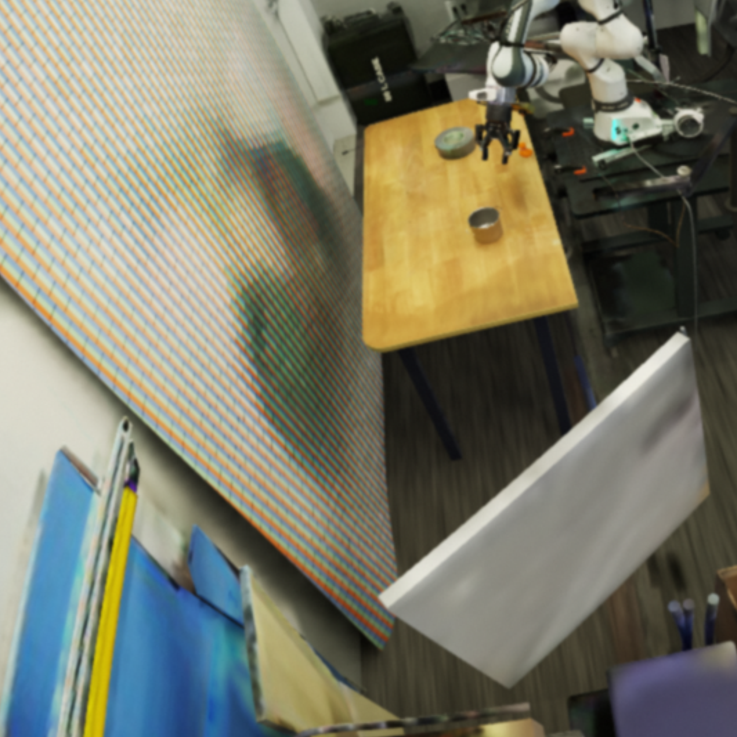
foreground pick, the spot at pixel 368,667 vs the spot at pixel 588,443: The spot at pixel 588,443.
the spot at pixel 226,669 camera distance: 1.39 m.
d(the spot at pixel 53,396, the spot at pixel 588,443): 0.85 m.
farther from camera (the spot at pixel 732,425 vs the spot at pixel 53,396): The spot at pixel 732,425.
